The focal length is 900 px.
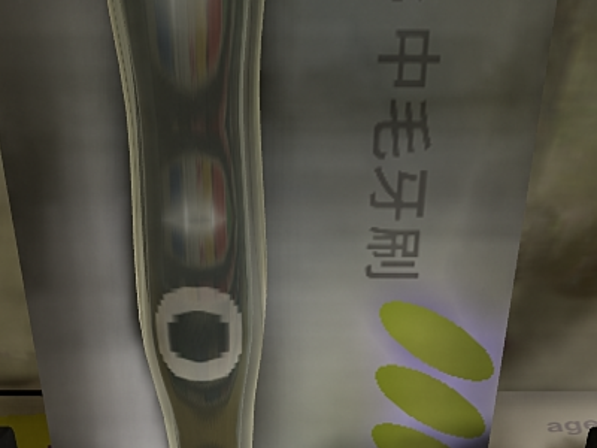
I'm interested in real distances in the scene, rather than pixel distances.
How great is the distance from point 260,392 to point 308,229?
2.3cm

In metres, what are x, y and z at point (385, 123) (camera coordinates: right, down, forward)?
(0.009, -0.010, 0.092)

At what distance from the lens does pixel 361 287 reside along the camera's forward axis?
102 mm

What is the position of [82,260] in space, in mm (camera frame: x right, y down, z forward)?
(-24, 4, 100)

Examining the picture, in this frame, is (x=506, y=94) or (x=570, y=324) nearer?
(x=506, y=94)

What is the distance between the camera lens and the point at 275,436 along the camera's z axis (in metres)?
0.11

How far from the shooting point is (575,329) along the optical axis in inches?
7.51

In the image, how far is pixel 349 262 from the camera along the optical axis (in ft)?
0.33

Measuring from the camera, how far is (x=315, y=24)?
8.8cm

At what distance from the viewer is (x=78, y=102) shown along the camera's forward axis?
0.09 meters

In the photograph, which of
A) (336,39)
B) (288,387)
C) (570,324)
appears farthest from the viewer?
(570,324)

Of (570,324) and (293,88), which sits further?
(570,324)

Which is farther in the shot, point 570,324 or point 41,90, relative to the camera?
point 570,324

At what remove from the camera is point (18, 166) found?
0.09 metres

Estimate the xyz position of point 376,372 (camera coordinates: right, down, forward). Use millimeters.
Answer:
(9, 18, 107)

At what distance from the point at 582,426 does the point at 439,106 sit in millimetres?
140

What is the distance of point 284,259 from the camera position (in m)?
0.10

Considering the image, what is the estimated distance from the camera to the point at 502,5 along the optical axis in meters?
0.09

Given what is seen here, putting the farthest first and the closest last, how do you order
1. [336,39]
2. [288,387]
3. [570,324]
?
[570,324] → [288,387] → [336,39]

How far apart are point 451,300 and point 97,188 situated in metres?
0.04

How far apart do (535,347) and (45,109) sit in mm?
136

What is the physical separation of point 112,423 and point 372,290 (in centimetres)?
3.7

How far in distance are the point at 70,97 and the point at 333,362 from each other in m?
0.04
